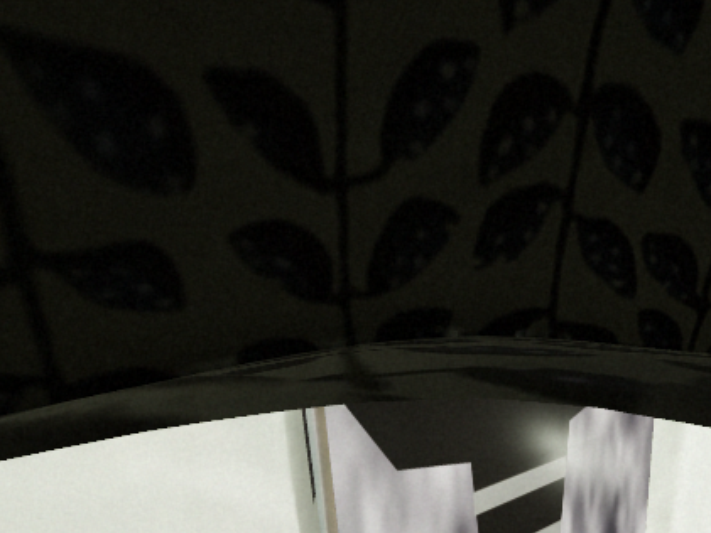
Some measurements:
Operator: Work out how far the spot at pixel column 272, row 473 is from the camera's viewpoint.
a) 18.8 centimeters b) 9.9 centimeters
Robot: b
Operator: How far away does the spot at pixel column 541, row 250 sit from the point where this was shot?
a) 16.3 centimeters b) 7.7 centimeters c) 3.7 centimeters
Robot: b
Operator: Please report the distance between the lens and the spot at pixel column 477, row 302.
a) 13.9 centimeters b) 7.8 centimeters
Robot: b
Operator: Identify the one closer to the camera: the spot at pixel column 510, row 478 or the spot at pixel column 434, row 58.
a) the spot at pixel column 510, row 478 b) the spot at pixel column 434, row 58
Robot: b
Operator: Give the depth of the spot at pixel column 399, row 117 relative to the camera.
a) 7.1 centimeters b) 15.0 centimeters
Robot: a
